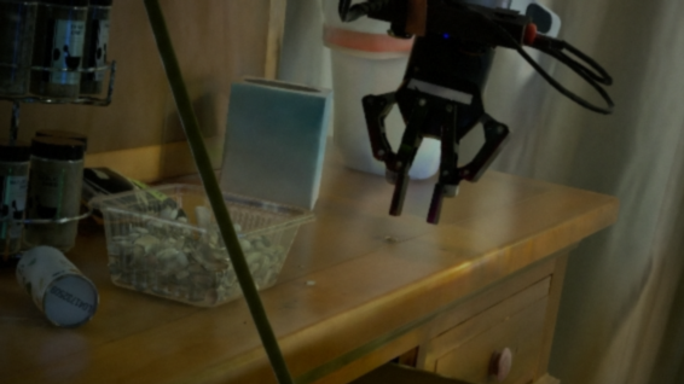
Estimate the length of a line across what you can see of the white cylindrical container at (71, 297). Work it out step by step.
Real span ≈ 3.9 cm
Edge pixels: (37, 306), (75, 268)
Apparent span = √((75 − 37)² + (306 − 268)²) = 54 px
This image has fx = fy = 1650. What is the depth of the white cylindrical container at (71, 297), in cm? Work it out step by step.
Depth = focal length × real span ÷ apparent span = 1650 × 3.9 ÷ 54 = 119.2 cm
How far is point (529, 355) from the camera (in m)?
2.265
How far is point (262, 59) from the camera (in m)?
2.096
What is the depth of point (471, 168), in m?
1.434
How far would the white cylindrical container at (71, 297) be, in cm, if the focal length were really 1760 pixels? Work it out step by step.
Depth = focal length × real span ÷ apparent span = 1760 × 3.9 ÷ 54 = 127.1 cm
